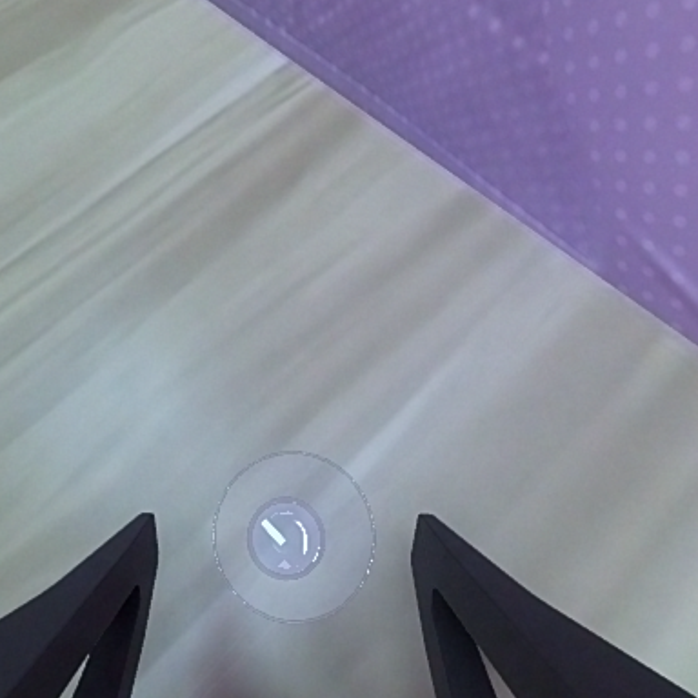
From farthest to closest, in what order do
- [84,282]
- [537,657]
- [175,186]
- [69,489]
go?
1. [175,186]
2. [84,282]
3. [69,489]
4. [537,657]

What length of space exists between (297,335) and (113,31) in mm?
175

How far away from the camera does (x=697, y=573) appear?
166 millimetres

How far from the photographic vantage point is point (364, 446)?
0.164 metres

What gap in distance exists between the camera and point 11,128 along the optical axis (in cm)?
19.1

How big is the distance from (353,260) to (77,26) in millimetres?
176

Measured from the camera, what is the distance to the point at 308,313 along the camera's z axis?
0.586 feet

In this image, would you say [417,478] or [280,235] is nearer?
[417,478]

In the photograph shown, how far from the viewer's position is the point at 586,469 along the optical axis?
0.567 feet

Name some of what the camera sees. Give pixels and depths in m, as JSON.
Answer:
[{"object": "clear shot glass", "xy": [315, 568], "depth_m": 0.135}]

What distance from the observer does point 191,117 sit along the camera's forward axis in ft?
0.674

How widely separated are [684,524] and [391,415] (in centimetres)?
9.3

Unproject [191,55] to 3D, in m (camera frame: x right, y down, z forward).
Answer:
(-0.073, -0.133, 0.219)

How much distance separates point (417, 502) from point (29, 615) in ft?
0.387

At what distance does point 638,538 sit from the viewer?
6.57 inches

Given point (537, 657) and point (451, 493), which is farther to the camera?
point (451, 493)

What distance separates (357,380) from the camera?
6.77 inches

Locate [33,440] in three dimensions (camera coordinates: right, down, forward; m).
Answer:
(-0.104, 0.030, 0.146)
